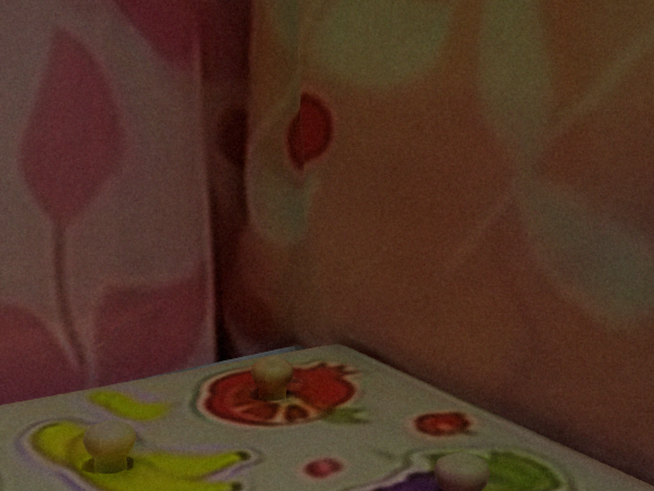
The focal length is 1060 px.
Is point <299, 91> nearer the camera than point <587, 60>, or is it the reverse? -> point <587, 60>
Looking at this photo, would you say point <271, 367> is nearer to the camera than point <294, 211>? -> yes
Work out which of point <330, 314> and point <430, 107> is closer to the camera. -> point <430, 107>
Need depth of point <155, 70> from the camera. (in meters) -> 0.386
